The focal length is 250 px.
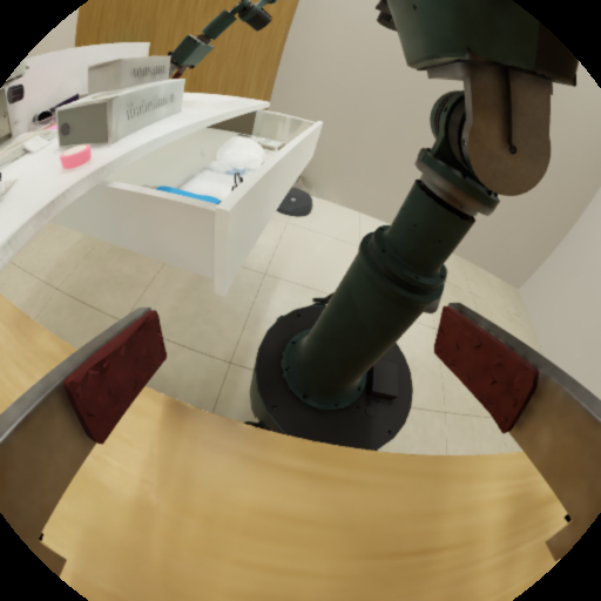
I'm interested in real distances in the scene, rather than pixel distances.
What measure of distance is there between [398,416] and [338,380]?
0.871 feet

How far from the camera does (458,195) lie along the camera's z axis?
228 millimetres

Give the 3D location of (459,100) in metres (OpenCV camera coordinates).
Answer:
(0.179, -0.225, 0.181)

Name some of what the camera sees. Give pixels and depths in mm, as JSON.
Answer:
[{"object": "light grey box", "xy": [113, 109], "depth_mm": 220}, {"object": "short pink cylinder", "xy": [81, 160], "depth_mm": 202}]

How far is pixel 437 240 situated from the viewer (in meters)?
0.286

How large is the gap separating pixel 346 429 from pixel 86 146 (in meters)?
0.777

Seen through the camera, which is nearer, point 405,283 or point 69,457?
point 69,457

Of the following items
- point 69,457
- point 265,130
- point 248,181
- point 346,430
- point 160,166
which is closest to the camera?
point 69,457

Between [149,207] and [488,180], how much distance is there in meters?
0.383

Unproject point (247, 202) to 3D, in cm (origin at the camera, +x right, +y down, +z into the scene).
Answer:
(-6.4, -11.8, 28.5)

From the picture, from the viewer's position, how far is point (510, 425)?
0.037m

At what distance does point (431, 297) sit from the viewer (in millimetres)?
346

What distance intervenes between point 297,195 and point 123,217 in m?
1.541

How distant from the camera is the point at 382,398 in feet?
2.173

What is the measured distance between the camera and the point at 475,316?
0.059 m

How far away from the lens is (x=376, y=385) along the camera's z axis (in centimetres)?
64.6

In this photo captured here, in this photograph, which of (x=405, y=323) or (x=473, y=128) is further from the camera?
(x=405, y=323)

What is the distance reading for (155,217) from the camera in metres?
0.265
